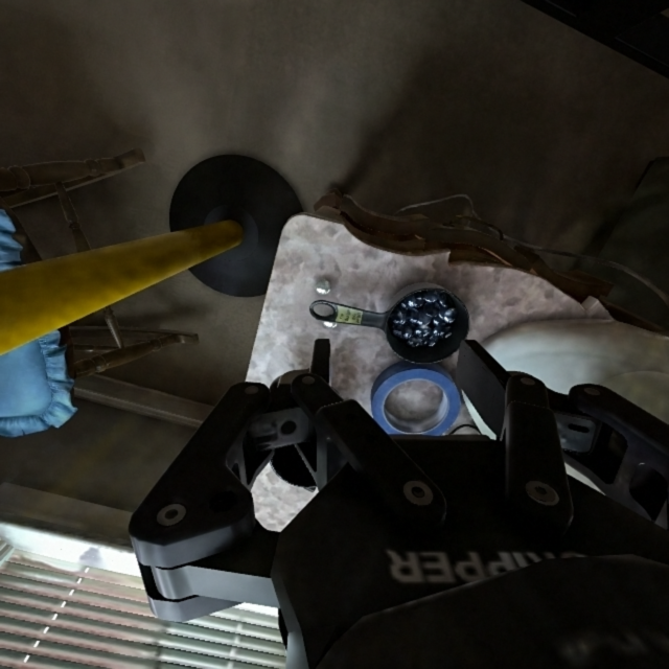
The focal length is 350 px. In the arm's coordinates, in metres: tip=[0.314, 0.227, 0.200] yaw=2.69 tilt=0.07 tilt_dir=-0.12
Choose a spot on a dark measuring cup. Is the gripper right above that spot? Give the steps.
Dark measuring cup: at (420, 354)
Where the gripper would land: (370, 259)
Gap right in the picture: about 0.061 m
Gap up in the picture: about -0.101 m
Picture right, in the arm's axes = (cos(yaw), sin(yaw)) = (cos(2.69), sin(2.69)) = (-0.900, 0.436)
Picture up, in the arm's axes = (-sin(yaw), cos(yaw)) = (-0.436, -0.900)
Move = gap right * picture right + gap up * picture up = 0.061 * (-0.900, 0.436) + (-0.101) * (-0.436, -0.900) = (-0.011, 0.117) m
New position = tip + move = (0.314, 0.227) + (-0.011, 0.117) = (0.303, 0.344) m
Distance to move = sqrt((-0.011)^2 + 0.117^2) = 0.118 m
Lined up (within 0.02 m)? 0.118 >= 0.02, so no
